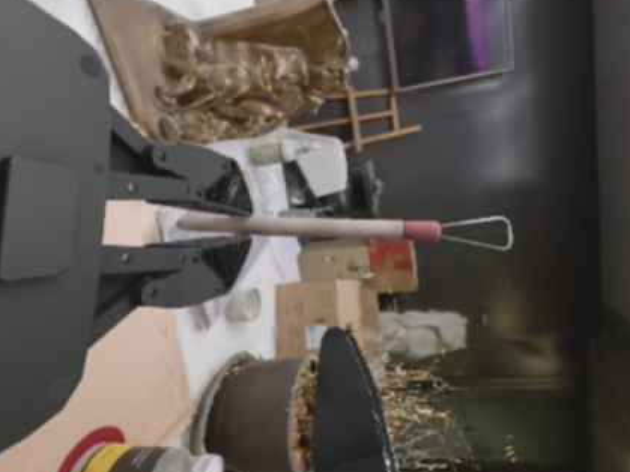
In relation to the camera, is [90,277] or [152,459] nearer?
[90,277]

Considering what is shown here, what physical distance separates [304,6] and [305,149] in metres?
0.38

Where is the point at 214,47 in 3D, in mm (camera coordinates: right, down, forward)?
(-198, -403, 591)

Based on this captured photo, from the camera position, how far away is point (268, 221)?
190 millimetres

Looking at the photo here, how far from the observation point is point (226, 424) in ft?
2.17

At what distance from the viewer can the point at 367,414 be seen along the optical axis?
121 mm

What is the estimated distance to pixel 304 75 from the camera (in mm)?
699

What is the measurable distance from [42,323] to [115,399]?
0.56m

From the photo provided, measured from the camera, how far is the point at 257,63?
2.084 ft

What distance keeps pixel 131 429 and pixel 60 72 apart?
0.63 metres

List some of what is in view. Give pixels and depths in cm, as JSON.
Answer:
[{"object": "white green spray bottle", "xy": [265, 157], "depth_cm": 88.1}, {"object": "sculpture", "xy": [269, 74], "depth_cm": 64.9}]

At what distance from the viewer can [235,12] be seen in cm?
55.4

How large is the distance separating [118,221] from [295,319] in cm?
60.6

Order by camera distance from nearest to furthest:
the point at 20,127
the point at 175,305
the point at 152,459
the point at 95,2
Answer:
the point at 20,127, the point at 175,305, the point at 152,459, the point at 95,2

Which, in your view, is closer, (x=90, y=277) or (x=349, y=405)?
(x=90, y=277)

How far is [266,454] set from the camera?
617mm

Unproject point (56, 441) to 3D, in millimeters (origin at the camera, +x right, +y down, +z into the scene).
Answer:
(-313, 246, 455)

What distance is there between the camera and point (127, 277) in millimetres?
112
